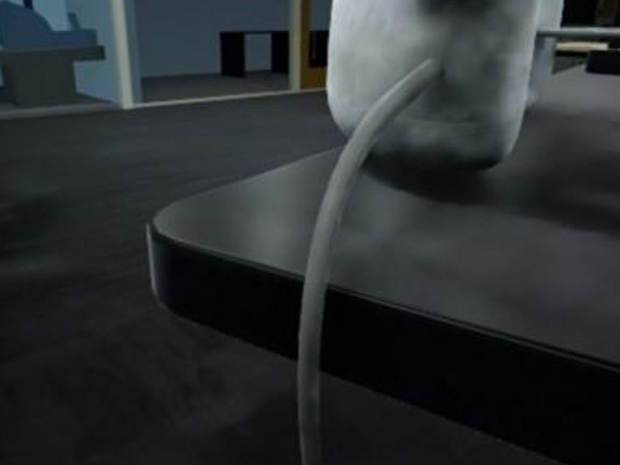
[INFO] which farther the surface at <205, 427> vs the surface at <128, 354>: The surface at <128, 354>.
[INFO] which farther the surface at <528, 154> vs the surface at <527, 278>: The surface at <528, 154>.
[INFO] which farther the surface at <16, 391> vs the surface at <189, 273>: The surface at <16, 391>.
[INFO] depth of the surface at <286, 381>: 5.0ft.
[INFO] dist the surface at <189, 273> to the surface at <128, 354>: 5.3ft.
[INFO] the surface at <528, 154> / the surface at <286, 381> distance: 4.6ft.
